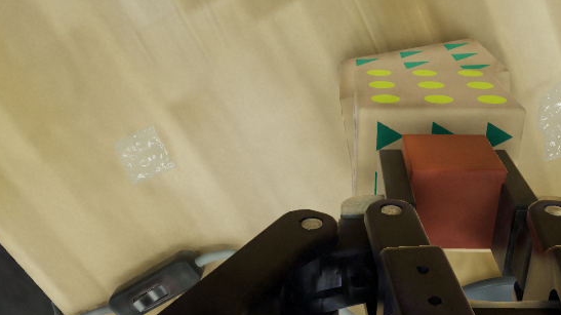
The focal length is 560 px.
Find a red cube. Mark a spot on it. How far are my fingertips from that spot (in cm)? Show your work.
Where the fingertips would meet: at (439, 178), depth ≈ 17.3 cm
Red cube: at (458, 178), depth ≈ 14.8 cm
Forward = object depth − fingertip depth = 14.8 − 17.3 = -2.5 cm
Right of the fingertips ≈ 0.0 cm
Down from the fingertips ≈ 0.2 cm
Distance = √(forward² + right² + down²) = √((-2.5)² + 0.0² + 0.2²) = 2.5 cm
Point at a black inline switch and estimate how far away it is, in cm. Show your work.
Position in the image: (166, 285)
Edge pixels: (147, 269), (165, 302)
Apparent size = √((165 − 147)² + (302 − 269)²) = 38 px
Physical size ≈ 2.3 cm
Distance = focal length × physical size ÷ apparent size = 560 × 2.3 ÷ 38 = 33.9 cm
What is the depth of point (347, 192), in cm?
32.7
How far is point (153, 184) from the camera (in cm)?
32.5
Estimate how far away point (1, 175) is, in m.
0.324
